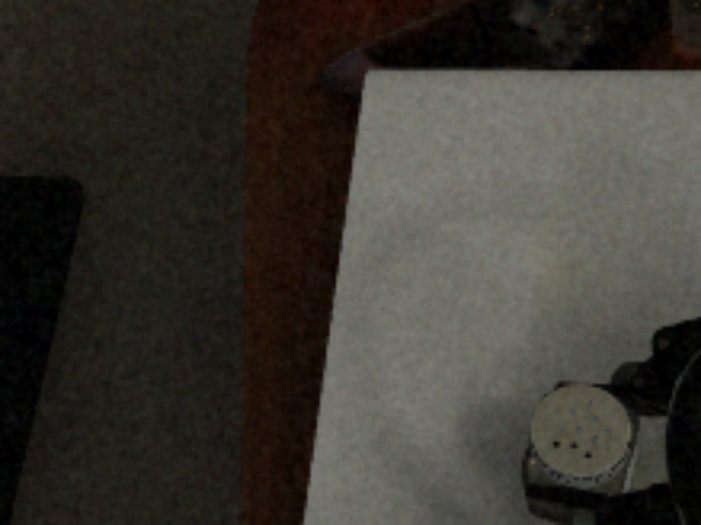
Input: How far does the camera sit from the shaker @ (536, 475)? Report lengths in centimeters. Roughly is fine. Digits only.
Output: 60
Input: From where this photo was taken, how far away is the surface at (641, 468)? Report lengths in centimeters. Roughly is fine. Digits only.
Output: 71
Input: Depth comparison between the surface at (526, 292) and the surface at (296, 497): which is farther?
Output: surface at (296, 497)
Input: What's the camera depth reading for the surface at (484, 280)? Report lengths in centimeters. Roughly is fine. Digits only.
Output: 76
Input: From the viewpoint of this shot, is the surface at (30, 417) under 300 cm away?
Output: Yep.
Input: Along the viewing direction, how far away is the surface at (404, 100)? Report lengths in centimeters. Roughly is fine. Digits only.
Output: 82
